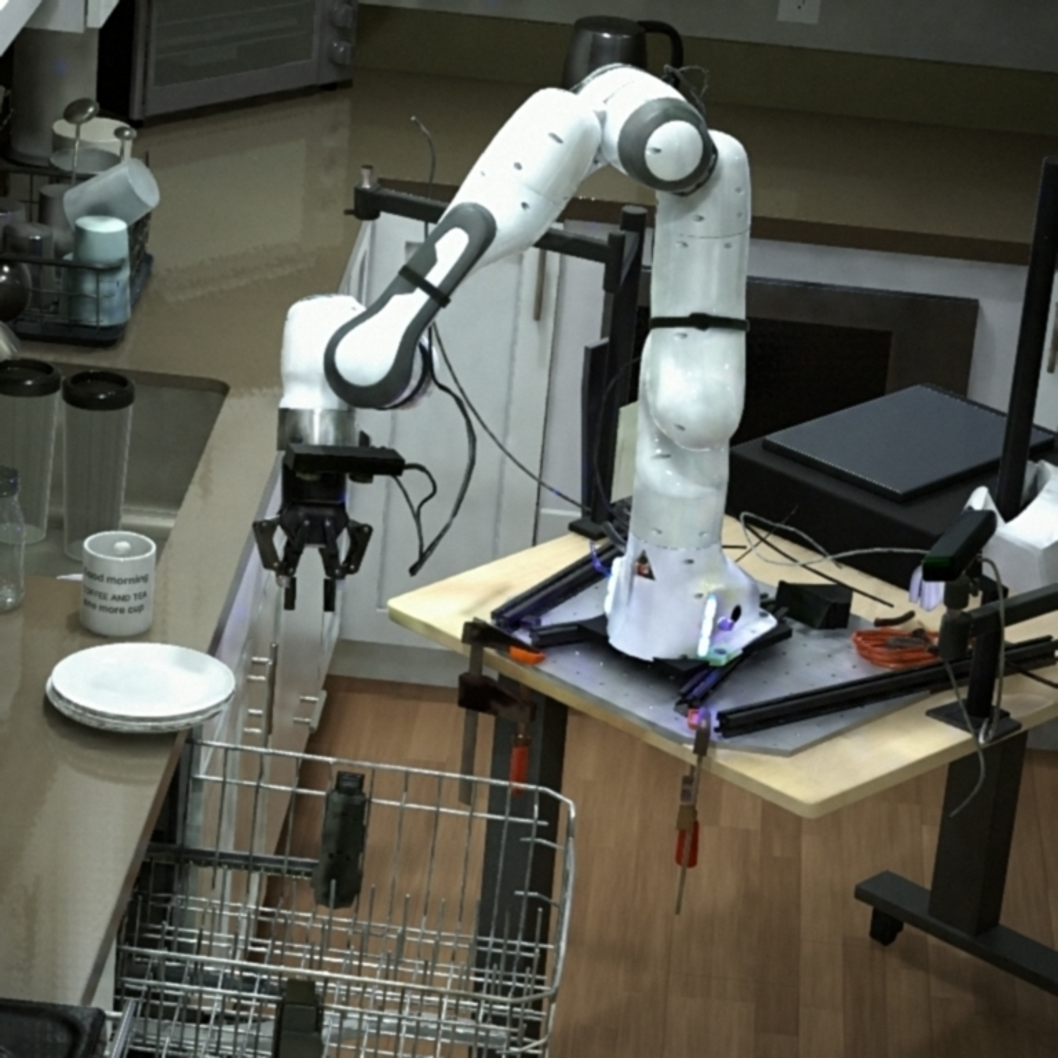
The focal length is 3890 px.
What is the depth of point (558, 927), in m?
4.415
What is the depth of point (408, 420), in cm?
627.9
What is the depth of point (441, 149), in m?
6.273
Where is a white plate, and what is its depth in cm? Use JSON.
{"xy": [154, 690], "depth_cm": 423.5}
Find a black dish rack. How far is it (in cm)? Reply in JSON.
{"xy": [81, 283], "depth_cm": 526.7}
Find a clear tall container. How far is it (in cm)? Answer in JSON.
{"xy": [88, 447], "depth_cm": 509.6}
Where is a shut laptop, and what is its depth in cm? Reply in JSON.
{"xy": [905, 427], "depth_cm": 521.2}
